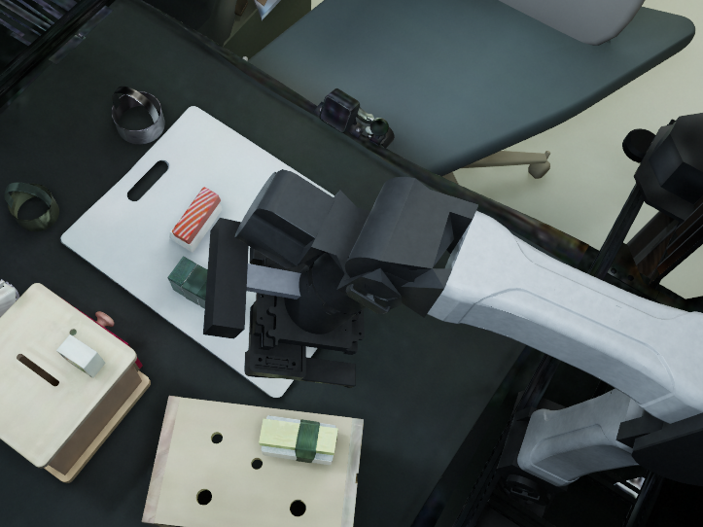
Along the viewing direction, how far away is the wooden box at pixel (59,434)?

742 millimeters

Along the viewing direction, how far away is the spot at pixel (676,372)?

444 millimeters

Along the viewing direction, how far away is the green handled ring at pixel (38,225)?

943 millimeters

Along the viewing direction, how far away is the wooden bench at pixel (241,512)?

708 millimeters

